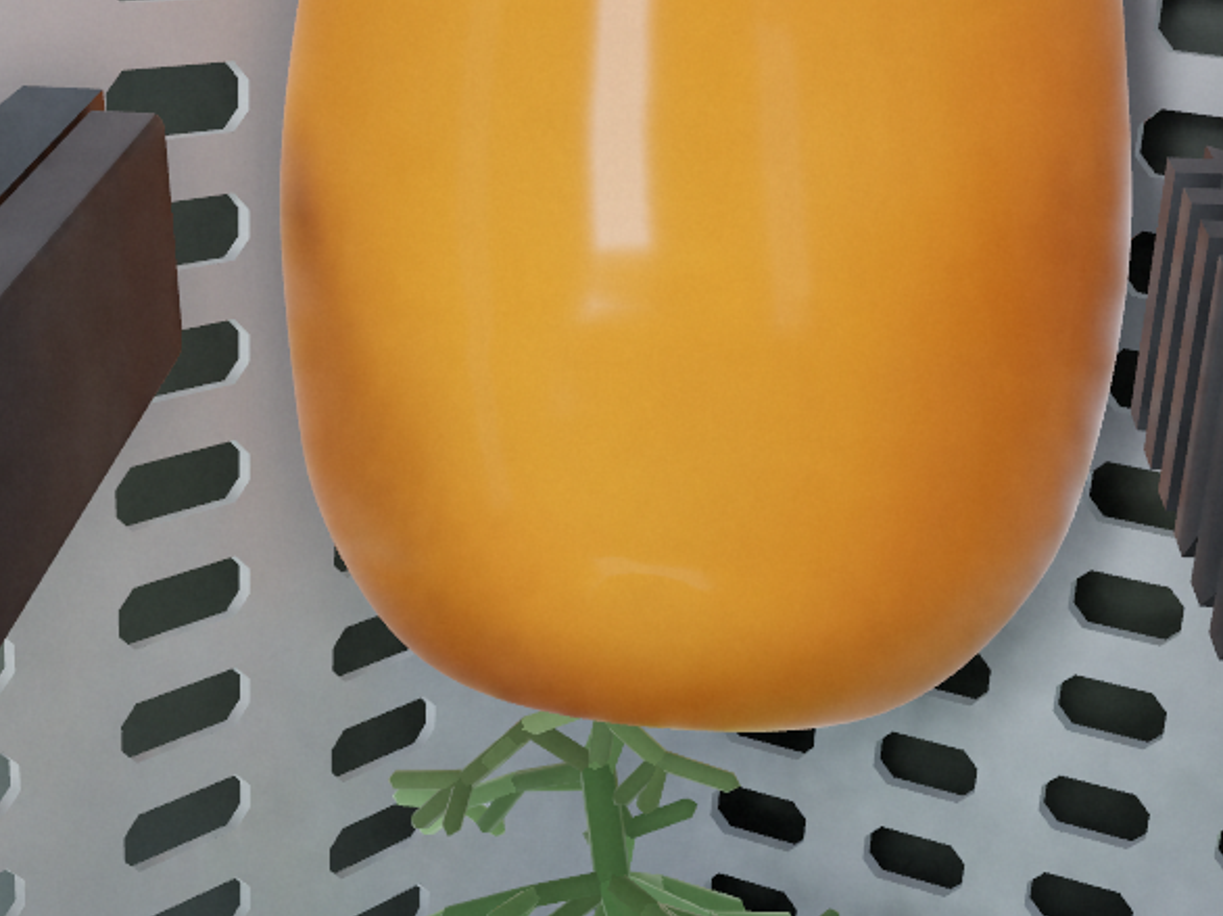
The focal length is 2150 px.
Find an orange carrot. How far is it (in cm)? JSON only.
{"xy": [735, 303], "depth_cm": 9.8}
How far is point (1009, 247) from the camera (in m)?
0.101
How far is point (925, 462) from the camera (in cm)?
10.3
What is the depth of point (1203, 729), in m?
0.136
